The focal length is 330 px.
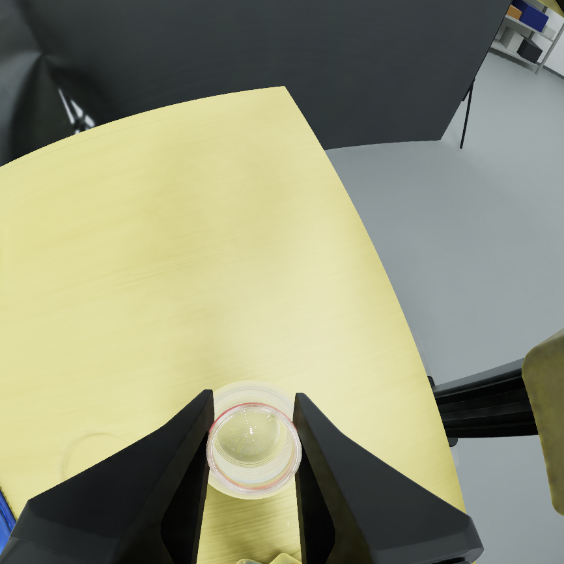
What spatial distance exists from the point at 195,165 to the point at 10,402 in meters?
0.386

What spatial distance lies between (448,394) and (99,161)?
0.703 metres

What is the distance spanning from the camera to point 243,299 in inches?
13.64

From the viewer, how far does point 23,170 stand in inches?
16.12

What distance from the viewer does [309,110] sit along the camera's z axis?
119.5cm

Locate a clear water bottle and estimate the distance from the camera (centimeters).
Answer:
(249, 460), 25.9 centimeters

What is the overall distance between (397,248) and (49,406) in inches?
48.96

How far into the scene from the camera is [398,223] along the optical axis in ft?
4.301

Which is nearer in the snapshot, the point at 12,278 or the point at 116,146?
the point at 12,278

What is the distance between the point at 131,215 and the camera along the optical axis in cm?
38.1

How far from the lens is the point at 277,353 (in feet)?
1.068

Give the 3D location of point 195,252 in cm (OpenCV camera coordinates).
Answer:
(-9.8, -3.4, 36.6)

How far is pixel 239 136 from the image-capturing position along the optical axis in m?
0.451

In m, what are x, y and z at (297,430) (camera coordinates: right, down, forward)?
(0.005, 0.046, 0.094)

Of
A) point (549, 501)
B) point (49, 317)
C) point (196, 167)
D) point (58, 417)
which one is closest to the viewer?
point (58, 417)

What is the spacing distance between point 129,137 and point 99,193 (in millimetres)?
115

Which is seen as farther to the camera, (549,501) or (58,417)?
(549,501)

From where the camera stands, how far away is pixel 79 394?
287 mm
